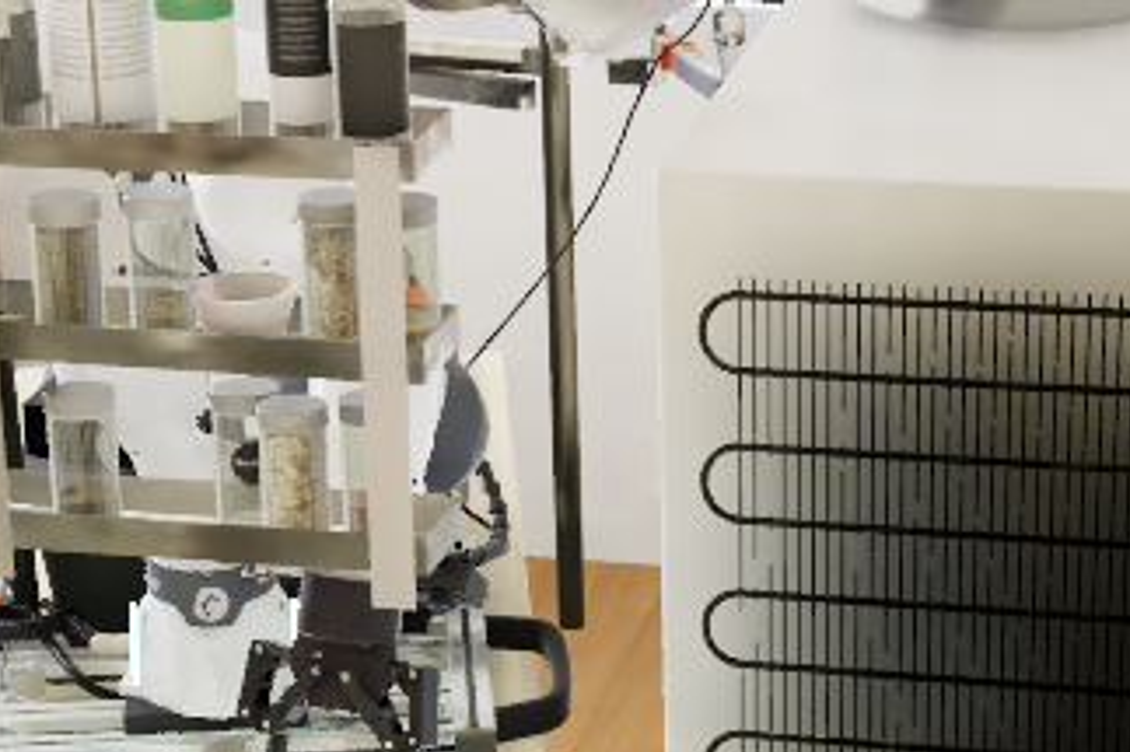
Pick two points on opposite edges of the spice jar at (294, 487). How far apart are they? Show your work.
Actual span ~ 5.9 cm
Opposite edges: (292, 434), (297, 527)
Span in the image = sqrt((297 - 292)**2 + (527 - 434)**2) = 93 px
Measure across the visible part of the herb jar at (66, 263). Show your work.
Actual span ~ 6.0 cm
Opposite edges: (65, 228), (70, 325)
Span in the image = sqrt((70 - 65)**2 + (325 - 228)**2) = 97 px
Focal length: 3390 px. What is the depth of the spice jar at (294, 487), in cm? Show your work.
Depth = focal length * actual span / span in the image = 3390 * 5.9 / 93 = 215.1 cm
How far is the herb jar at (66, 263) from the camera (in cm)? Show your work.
Depth = focal length * actual span / span in the image = 3390 * 6.0 / 97 = 209.7 cm
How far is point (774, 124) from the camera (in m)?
2.083
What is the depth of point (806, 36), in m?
2.281
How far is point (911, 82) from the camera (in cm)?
216.4
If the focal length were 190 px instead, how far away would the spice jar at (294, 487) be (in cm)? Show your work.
Depth = focal length * actual span / span in the image = 190 * 5.9 / 93 = 12.1 cm
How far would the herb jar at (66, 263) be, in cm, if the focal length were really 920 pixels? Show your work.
Depth = focal length * actual span / span in the image = 920 * 6.0 / 97 = 56.9 cm
